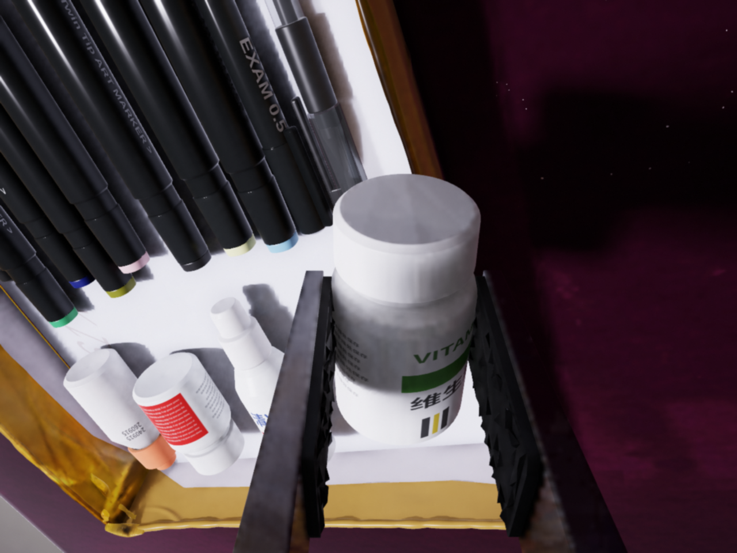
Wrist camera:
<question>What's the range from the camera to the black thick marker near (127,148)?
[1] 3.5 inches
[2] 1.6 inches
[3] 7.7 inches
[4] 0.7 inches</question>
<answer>[3]</answer>
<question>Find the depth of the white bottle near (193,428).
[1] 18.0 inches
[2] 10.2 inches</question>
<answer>[2]</answer>
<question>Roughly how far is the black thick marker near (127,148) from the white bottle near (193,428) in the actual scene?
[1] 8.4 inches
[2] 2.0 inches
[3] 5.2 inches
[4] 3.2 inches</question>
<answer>[3]</answer>
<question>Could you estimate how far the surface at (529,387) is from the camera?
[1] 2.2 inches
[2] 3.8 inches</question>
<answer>[2]</answer>
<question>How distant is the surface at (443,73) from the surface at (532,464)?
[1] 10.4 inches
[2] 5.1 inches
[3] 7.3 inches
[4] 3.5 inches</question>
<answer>[2]</answer>
